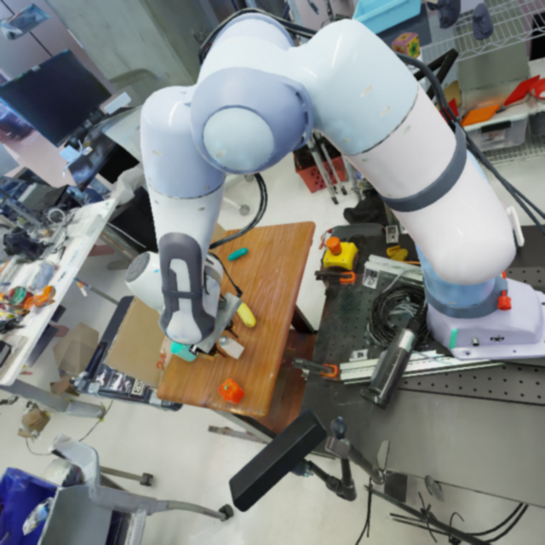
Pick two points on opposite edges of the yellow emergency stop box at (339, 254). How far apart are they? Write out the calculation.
True size: about 9.3 cm
Edge pixels: (325, 252), (358, 258)
Size in pixels = sqrt((358 - 325)^2 + (258 - 252)^2) = 34 px
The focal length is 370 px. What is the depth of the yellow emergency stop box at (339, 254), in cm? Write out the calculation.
Distance from the camera = focal length * true size / size in pixels = 370 * 9.3 / 34 = 101.2 cm
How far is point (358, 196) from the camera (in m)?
2.127
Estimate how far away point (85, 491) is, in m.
1.017
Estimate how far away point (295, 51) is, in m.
0.379
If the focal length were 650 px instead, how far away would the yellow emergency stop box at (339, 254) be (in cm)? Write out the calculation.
Distance from the camera = focal length * true size / size in pixels = 650 * 9.3 / 34 = 177.8 cm
